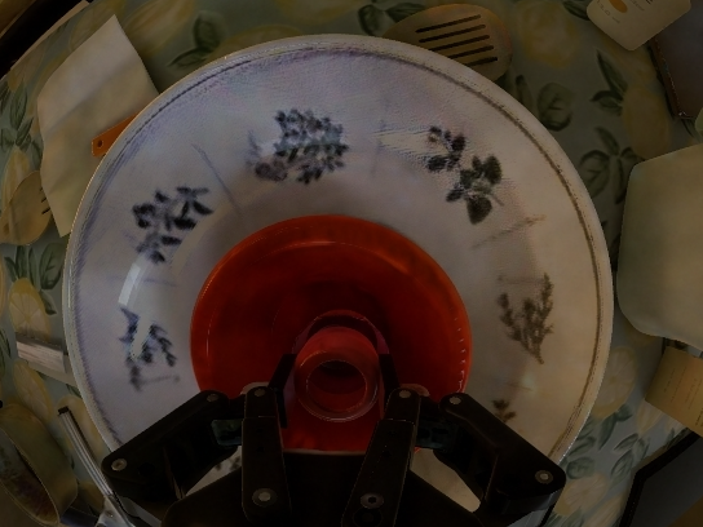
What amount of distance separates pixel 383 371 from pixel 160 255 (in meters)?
0.156

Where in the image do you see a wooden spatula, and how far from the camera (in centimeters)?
[13, 225], 20.6 centimeters

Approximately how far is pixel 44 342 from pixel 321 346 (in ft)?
0.964

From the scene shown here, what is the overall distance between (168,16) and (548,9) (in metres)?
0.325

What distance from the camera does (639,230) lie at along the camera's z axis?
0.186m

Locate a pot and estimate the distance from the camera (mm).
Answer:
[41, 470], 190 mm

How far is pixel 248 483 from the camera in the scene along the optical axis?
67 mm

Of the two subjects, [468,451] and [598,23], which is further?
[598,23]

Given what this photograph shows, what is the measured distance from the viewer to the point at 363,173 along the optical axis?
19.5cm

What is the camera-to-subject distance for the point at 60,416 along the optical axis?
0.219m

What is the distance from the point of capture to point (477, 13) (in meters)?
0.176

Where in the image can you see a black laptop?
(654,503)

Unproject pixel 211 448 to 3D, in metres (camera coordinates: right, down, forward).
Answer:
(-0.057, 0.074, 0.111)

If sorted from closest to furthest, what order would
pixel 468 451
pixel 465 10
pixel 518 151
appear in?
pixel 468 451
pixel 518 151
pixel 465 10

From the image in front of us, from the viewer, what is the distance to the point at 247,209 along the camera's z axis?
19.9 cm

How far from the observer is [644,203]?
0.181 m

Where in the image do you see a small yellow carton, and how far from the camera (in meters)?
[679,375], 0.194 meters

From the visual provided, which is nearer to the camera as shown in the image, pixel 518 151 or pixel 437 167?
pixel 518 151

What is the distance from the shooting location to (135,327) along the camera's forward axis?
0.188 metres

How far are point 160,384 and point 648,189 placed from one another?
386 mm

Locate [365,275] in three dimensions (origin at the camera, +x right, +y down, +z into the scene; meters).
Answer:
(0.008, 0.007, 0.186)
